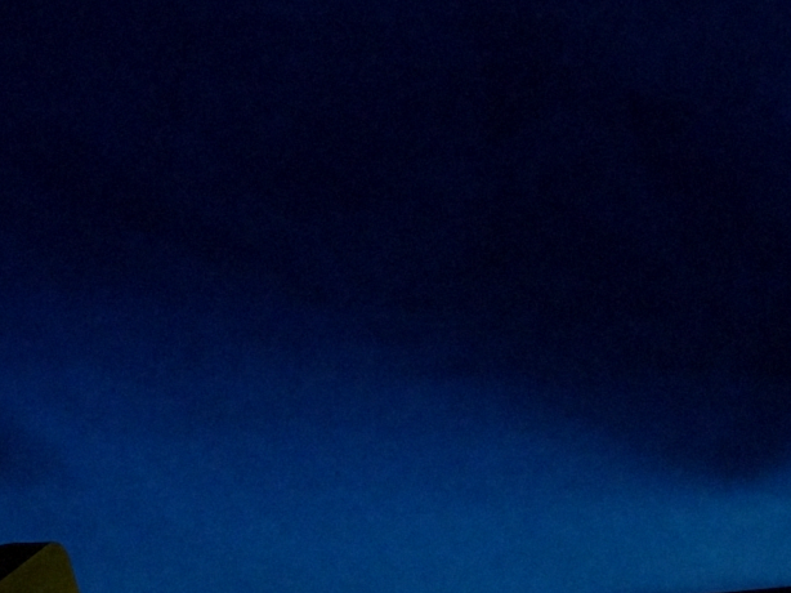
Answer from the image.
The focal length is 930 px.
The TCP must translate sideways to align with the surface at <429, 476>, by 3 mm to the left.
The forward offset of the surface at <573, 540> from the gripper's fingertips along the approach axis is 17 mm.
Ignoring sideways offset, the surface at <429, 476> is ahead of the fingertips along the tool axis by 9 mm.
Relative to the end effector, the surface at <573, 540> falls on the right.
